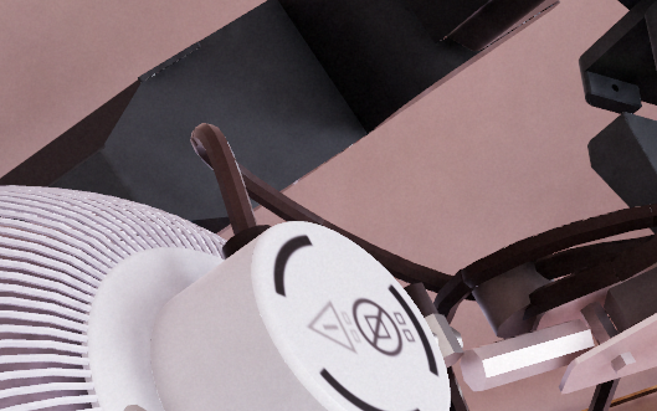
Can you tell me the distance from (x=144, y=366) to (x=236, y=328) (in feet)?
0.08

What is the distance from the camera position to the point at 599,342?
0.33 meters

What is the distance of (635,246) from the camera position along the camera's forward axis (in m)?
0.32

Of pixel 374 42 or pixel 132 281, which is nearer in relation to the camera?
pixel 132 281

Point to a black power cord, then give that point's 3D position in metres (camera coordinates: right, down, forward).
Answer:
(584,226), at (0.057, 0.005, 0.323)

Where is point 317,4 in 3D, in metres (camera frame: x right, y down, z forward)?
(-0.005, -0.097, 0.703)

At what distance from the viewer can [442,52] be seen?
66.6cm

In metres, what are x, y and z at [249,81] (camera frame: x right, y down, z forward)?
(-0.040, -0.062, 0.729)

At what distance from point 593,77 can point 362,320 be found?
0.503 feet

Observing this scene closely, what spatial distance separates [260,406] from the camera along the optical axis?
27.2 centimetres

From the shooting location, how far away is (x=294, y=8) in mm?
728

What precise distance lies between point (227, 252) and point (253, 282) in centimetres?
2.9

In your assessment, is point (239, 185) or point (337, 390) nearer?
point (337, 390)

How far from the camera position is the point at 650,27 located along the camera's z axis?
0.39 m

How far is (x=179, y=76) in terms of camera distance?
2.361 ft

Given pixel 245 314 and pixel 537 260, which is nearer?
pixel 245 314

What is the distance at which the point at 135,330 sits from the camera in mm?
294

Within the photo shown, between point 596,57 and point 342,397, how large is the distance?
177 millimetres
